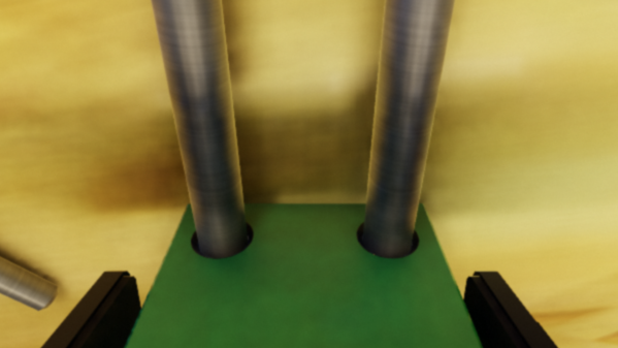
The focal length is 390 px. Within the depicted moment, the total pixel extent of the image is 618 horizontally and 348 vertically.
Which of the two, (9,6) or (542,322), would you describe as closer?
(9,6)

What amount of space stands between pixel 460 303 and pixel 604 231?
0.258ft

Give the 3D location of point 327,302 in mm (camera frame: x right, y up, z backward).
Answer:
(4, -31, -95)

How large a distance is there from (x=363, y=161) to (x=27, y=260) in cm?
12.7

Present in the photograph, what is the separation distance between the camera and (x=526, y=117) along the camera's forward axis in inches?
4.47

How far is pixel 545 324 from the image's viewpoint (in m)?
0.163

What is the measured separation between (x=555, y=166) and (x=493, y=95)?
0.112 feet

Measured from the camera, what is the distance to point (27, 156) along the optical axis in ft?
0.397

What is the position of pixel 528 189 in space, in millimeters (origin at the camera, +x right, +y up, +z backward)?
(71, -5, -127)

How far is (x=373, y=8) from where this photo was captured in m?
0.098

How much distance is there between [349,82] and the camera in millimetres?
108

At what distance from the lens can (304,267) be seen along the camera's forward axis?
0.104m

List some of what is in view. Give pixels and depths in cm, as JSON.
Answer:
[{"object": "rod", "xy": [207, 131], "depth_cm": 9.0}, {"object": "pin", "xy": [45, 293], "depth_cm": 14.3}]

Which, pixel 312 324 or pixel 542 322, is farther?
pixel 542 322

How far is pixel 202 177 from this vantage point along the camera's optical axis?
9.6 cm

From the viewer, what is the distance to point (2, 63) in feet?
0.347

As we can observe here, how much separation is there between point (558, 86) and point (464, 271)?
72mm
